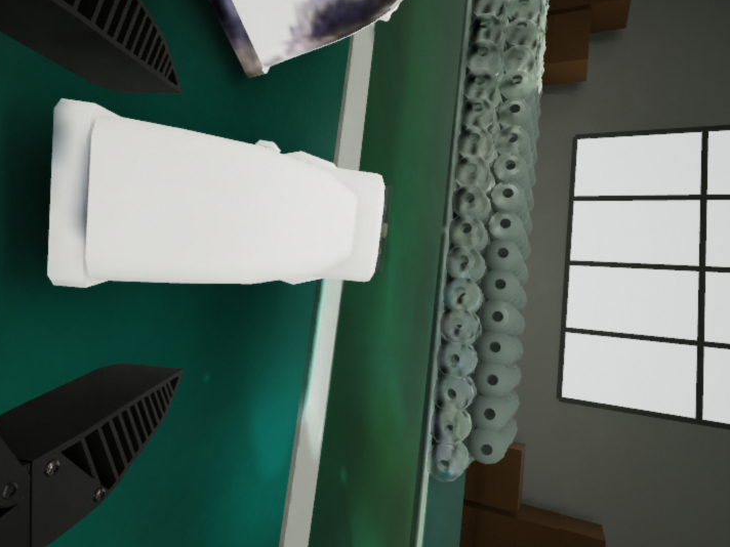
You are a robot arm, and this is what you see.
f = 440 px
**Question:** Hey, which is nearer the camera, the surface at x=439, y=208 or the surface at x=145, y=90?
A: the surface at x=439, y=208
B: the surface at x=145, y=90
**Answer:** B

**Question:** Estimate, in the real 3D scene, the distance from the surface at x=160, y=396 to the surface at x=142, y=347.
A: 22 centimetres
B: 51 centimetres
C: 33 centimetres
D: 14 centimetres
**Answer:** D

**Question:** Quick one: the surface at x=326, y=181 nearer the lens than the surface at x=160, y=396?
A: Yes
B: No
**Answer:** B

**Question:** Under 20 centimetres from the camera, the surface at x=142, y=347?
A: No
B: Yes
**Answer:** A

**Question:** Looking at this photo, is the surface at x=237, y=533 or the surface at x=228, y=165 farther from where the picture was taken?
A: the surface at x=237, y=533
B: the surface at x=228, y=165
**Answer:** A

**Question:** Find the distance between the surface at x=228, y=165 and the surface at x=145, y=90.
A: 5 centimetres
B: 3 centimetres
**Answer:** A

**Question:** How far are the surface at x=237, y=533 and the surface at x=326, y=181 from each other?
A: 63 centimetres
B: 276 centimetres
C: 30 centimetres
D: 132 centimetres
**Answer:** C

